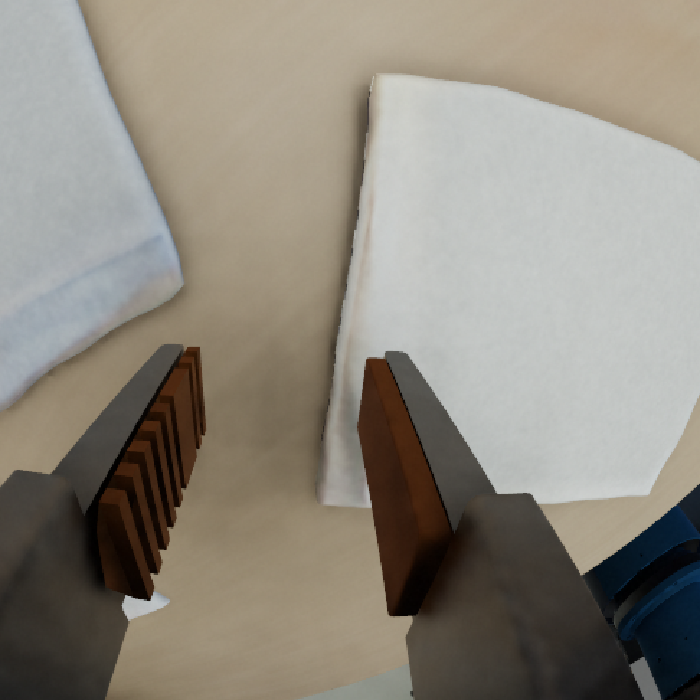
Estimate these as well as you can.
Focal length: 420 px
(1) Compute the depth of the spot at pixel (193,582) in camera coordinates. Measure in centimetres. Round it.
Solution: 17cm
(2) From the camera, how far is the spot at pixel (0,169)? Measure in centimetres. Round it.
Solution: 9cm
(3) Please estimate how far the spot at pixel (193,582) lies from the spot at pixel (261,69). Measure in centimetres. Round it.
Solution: 22cm
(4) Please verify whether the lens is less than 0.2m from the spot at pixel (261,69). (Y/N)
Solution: Y
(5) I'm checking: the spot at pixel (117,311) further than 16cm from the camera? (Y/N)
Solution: N
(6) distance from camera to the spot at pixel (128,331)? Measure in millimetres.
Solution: 122mm
